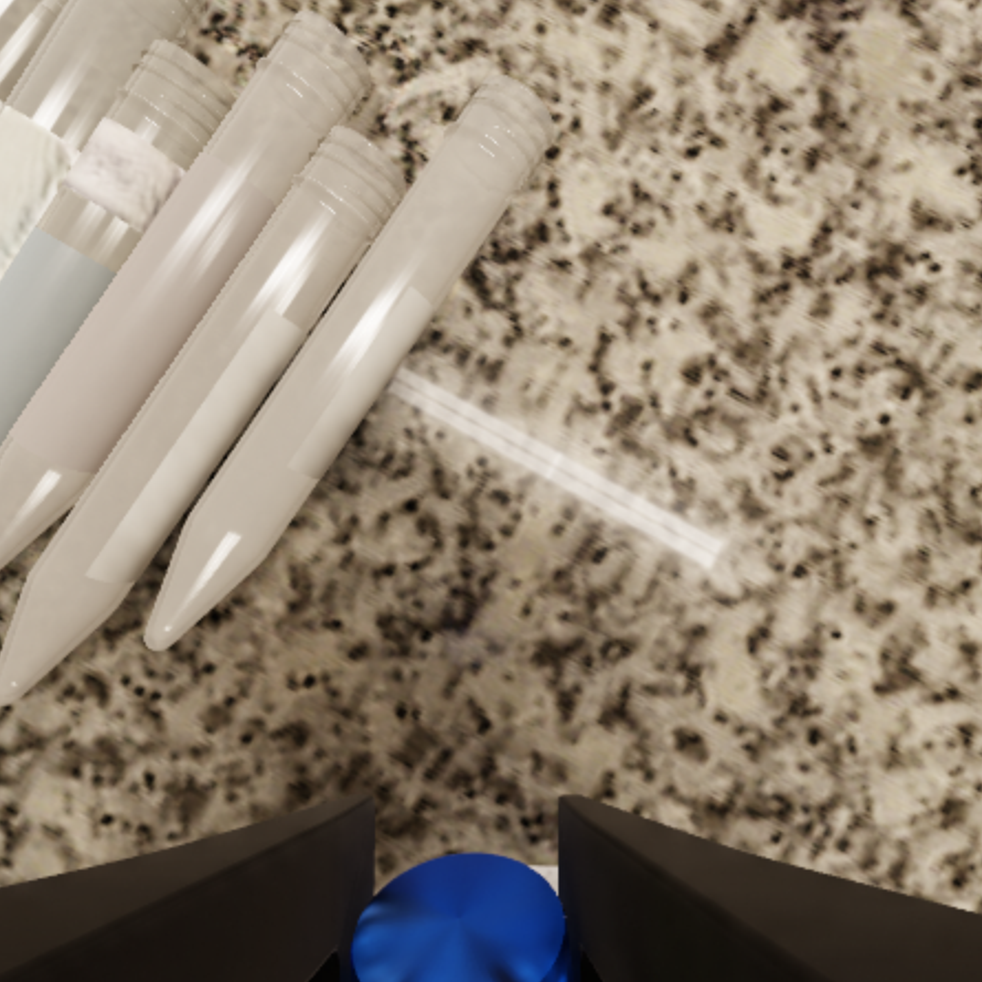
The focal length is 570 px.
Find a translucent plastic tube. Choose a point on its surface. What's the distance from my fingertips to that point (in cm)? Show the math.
Where the fingertips would meet: pixel (466, 858), depth ≈ 6.3 cm
Translucent plastic tube: pixel (58, 603), depth ≈ 9.6 cm
Ahead = object depth − fingertip depth = 9.6 − 6.3 = 3.3 cm
Right of the fingertips ≈ -7.0 cm
Down from the fingertips ≈ -1.9 cm
Straight-line distance = √(ahead² + right² + down²) = √(3.3² + (-7.0)² + (-1.9)²) = 8.0 cm
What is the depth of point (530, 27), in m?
0.12
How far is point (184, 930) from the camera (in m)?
0.03
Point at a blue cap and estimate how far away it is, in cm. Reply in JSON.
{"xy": [424, 943], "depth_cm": 5.0}
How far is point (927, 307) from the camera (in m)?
0.11
